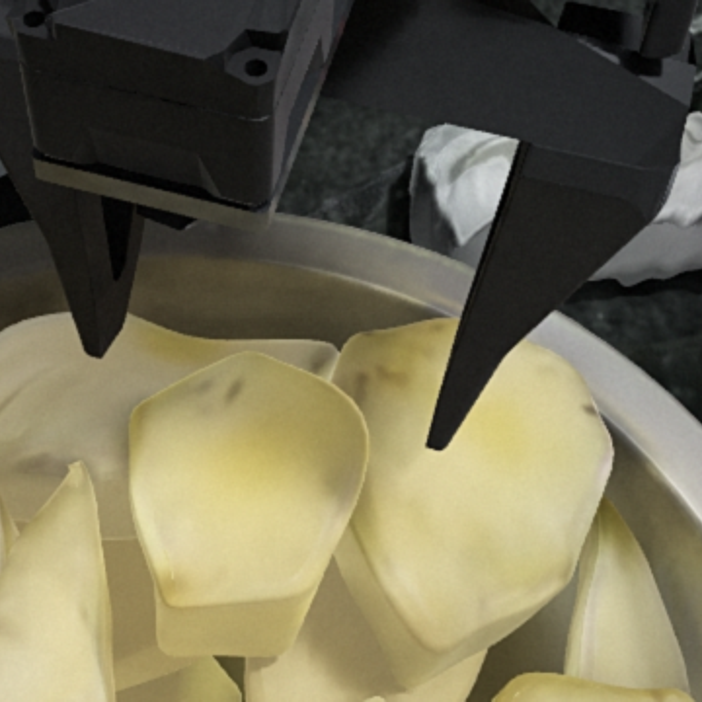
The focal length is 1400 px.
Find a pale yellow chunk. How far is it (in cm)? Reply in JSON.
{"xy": [234, 584], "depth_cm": 28.1}
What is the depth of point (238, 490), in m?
0.290
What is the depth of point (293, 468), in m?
0.291
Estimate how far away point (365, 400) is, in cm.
31.9
